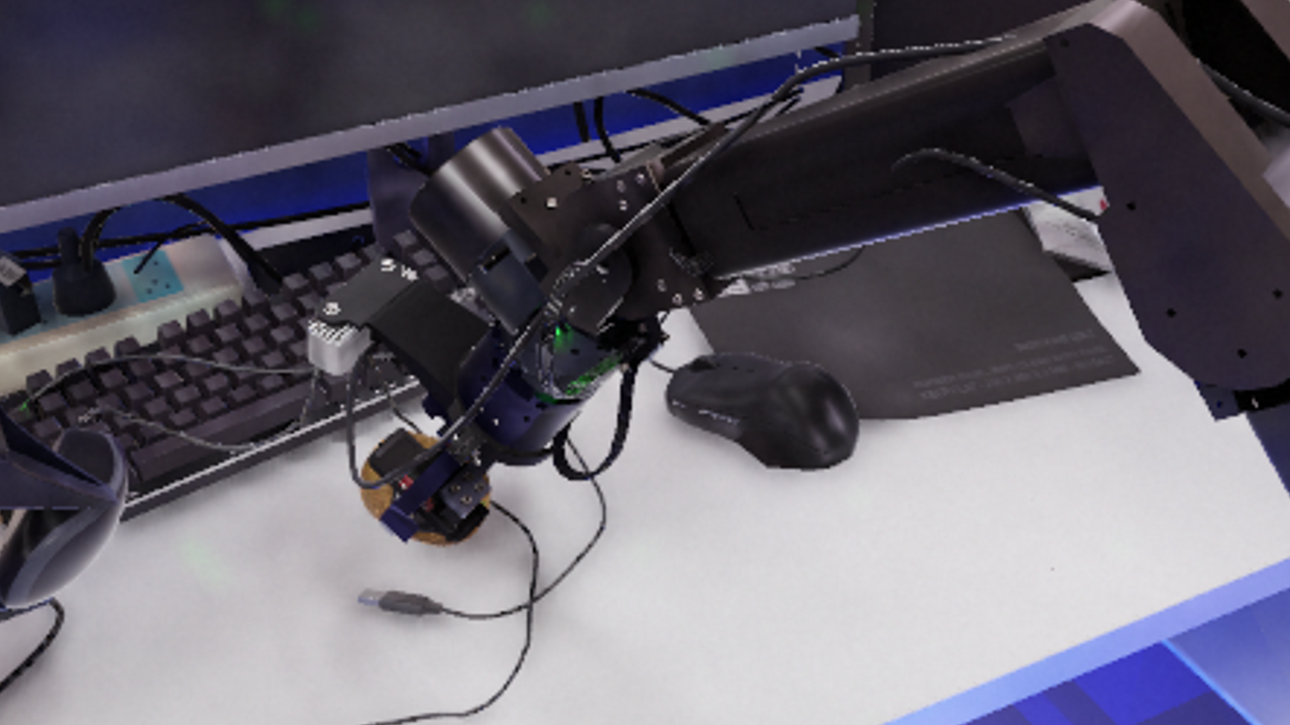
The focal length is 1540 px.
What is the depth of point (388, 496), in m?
0.807
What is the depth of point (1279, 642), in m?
1.102
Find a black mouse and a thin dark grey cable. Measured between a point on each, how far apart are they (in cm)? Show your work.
Black mouse: at (778, 429), depth: about 86.9 cm
Thin dark grey cable: at (420, 607), depth: about 79.2 cm
Gap in the image plane: about 21.4 cm
Depth gap = 86.9 - 79.2 = 7.7 cm
Total distance = sqrt(gap in the image plane^2 + depth gap^2) = sqrt(21.4^2 + 7.7^2) = 22.7 cm
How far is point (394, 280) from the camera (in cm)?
77.0
